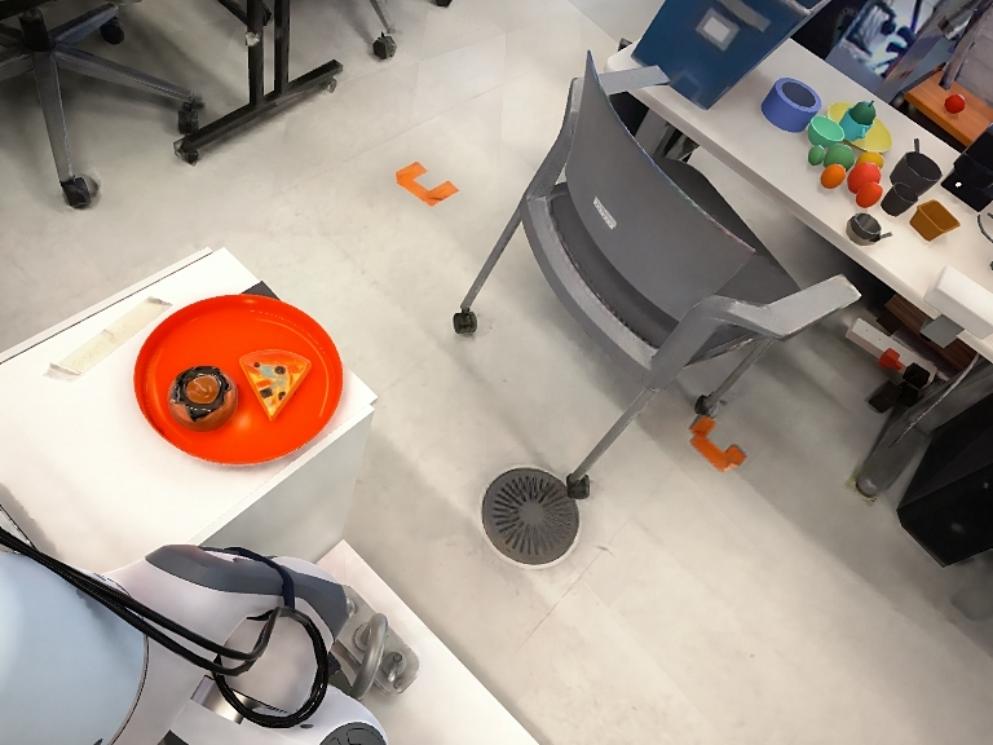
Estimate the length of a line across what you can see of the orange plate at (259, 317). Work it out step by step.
Real size ≈ 18.5 cm
Opposite edges: (133, 379), (342, 379)
Size in the image = 342 - 133 = 209 px
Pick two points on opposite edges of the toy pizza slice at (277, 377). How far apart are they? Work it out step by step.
Real size ≈ 5.8 cm
Opposite edges: (253, 391), (308, 360)
Size in the image = √((308 - 253)² + (391 - 360)²) = 63 px
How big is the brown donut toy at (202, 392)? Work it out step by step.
Real size ≈ 5.9 cm
Opposite edges: (202, 366), (202, 431)
Size in the image = 431 - 366 = 65 px
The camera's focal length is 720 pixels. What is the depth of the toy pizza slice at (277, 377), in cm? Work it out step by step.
Depth = focal length · real size / size in the image = 720 · 5.8 / 63 = 66.3 cm
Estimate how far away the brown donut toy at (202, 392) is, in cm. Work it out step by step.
Depth = focal length · real size / size in the image = 720 · 5.9 / 65 = 65.4 cm
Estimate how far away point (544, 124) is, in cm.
233.5
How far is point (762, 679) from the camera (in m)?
1.531
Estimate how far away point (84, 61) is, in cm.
179.3
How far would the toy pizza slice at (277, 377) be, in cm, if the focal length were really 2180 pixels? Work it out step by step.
Depth = focal length · real size / size in the image = 2180 · 5.8 / 63 = 200.7 cm
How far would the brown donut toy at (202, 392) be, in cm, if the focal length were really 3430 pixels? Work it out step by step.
Depth = focal length · real size / size in the image = 3430 · 5.9 / 65 = 311.3 cm
